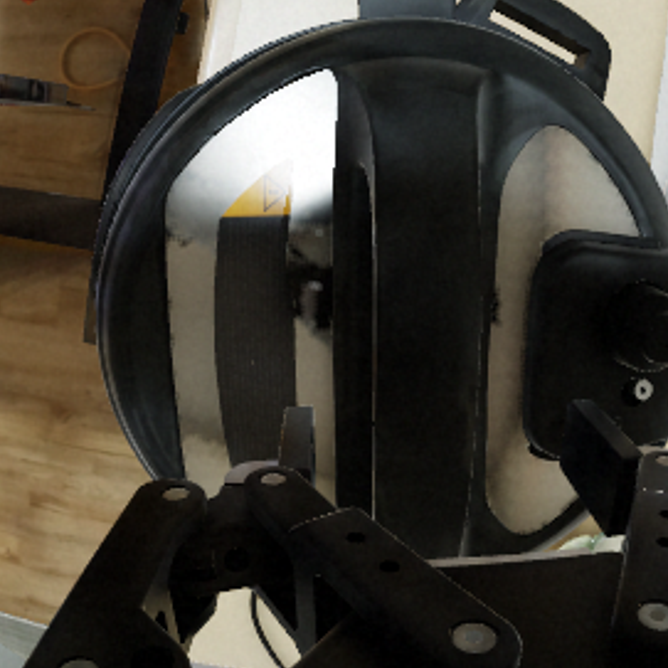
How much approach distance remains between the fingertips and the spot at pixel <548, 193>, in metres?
0.069 metres

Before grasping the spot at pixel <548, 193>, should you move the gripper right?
Yes

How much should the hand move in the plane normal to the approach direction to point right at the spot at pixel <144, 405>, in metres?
0.107 metres left / 0.021 metres down

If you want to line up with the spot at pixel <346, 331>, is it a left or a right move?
Left

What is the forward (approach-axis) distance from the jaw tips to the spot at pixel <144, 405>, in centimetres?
7.1 centimetres

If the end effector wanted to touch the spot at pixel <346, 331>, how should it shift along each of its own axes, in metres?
0.025 metres left / 0.012 metres up / 0.061 metres forward

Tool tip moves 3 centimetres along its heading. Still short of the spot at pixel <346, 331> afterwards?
Yes

